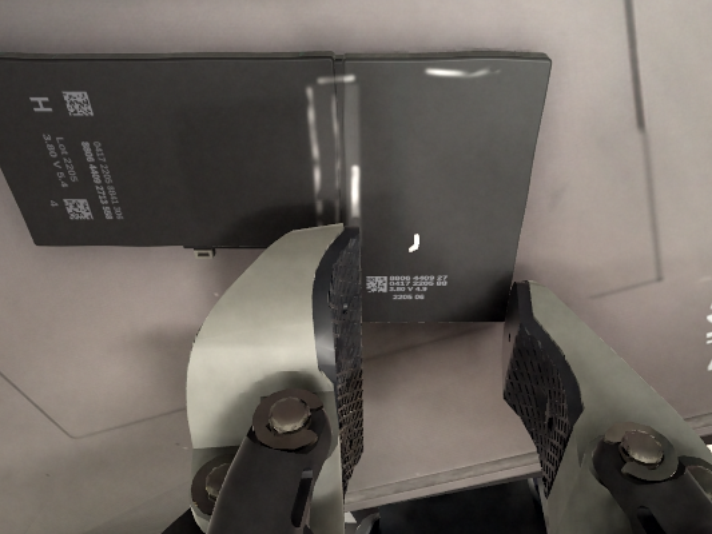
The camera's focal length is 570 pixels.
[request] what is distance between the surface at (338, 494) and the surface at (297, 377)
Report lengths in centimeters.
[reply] 1.7cm
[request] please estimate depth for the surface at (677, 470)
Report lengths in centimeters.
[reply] 7.2cm
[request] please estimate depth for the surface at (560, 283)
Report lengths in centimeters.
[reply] 12.5cm
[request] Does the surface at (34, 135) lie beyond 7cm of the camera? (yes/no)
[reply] Yes
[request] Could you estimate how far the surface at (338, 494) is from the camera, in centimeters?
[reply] 7.8cm
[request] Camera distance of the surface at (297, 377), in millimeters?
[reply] 77mm
